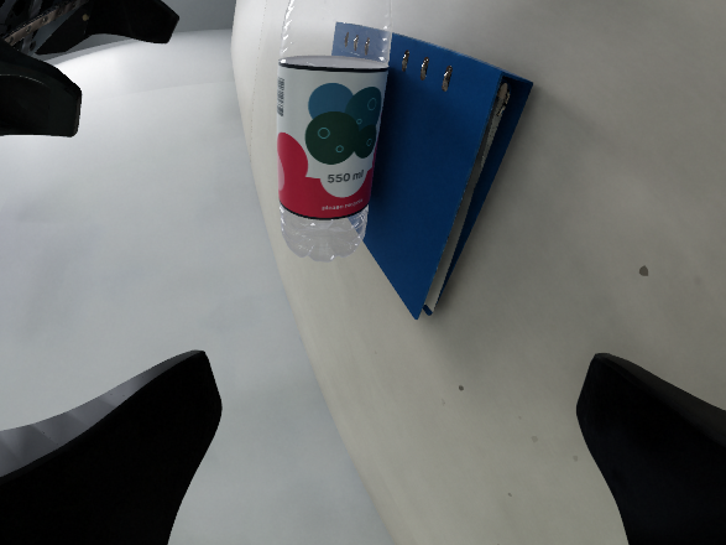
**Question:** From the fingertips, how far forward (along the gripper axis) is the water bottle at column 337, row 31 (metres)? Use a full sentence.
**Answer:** The fingertips would come level with the water bottle at column 337, row 31 after a forward move of 0.087m.

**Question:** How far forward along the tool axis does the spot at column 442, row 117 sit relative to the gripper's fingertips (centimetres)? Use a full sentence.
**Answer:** The spot at column 442, row 117 lies ahead of the gripper tips, along the gripper axis, by 9.2cm.

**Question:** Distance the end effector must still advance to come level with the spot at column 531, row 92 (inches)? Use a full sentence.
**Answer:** Along the tool axis, the spot at column 531, row 92 sits beyond the tool tip by 2.9in.

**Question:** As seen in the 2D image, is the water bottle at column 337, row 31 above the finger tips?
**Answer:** Yes.

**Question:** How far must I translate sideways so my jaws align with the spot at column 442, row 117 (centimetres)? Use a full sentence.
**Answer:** Measured sideways from the fingers, the position of the spot at column 442, row 117 is 2.0cm to the right.

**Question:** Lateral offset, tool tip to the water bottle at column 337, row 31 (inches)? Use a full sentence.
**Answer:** I need to move sideways to line up with the water bottle at column 337, row 31, and the move is 1.1in to the left.

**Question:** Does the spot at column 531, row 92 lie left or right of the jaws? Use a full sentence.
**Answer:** Relative to the end effector, the spot at column 531, row 92 falls on the right.

